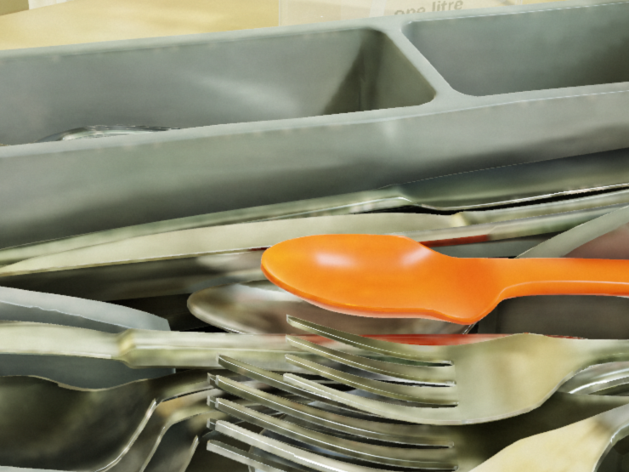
Quick one: depth of the orange spoon at (327, 278)? Give it in inches. Round it. -> roughly 12 inches
When you look at this picture and think about how far things are from the camera, which would you say is nearer, the metal fork at (510, 386) or the knife at (521, 185)? -> the metal fork
Work out how far the spot at pixel (566, 51) is from the camera's viewpoint. Give it in inches. Round it. -> roughly 17 inches
Can you tell how far the spot at pixel (274, 254) is from the camera? Give it in inches. Round it. -> roughly 12 inches
Depth to the spot at pixel (291, 470), please. Give it in inches. Round it. -> roughly 10 inches
is the spot at pixel (219, 153) further away than 20 inches from cam
Reply YES or NO. -> NO
is the spot at pixel (308, 270) behind the spot at pixel (144, 71) depth-wise
Reply YES or NO. -> NO
What is the depth value of the spot at pixel (607, 285)? Give it in inches. Round it. -> roughly 12 inches
